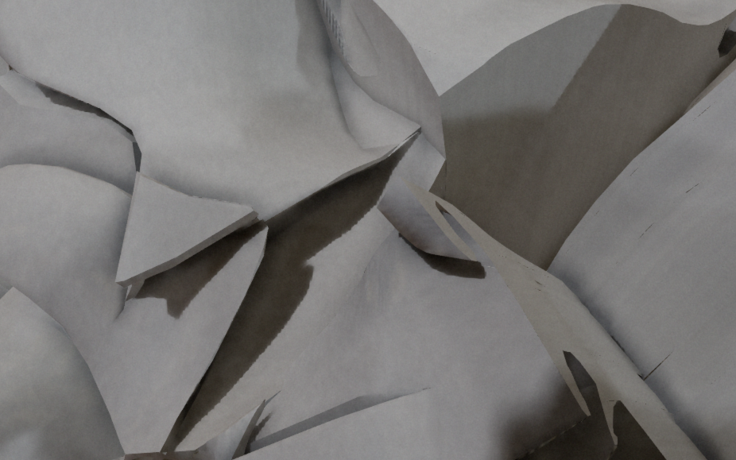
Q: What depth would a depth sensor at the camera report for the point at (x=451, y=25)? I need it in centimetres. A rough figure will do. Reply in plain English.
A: 11 centimetres from the camera.
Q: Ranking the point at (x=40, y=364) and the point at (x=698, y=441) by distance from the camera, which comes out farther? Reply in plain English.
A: the point at (x=40, y=364)
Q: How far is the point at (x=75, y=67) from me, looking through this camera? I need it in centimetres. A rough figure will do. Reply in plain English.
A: Close to 12 centimetres.
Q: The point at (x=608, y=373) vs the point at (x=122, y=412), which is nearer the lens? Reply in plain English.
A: That's the point at (x=608, y=373).
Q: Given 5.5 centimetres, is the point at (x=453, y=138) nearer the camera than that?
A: No
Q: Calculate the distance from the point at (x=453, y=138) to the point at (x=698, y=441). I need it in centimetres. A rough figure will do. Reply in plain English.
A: It comes to 5 centimetres.
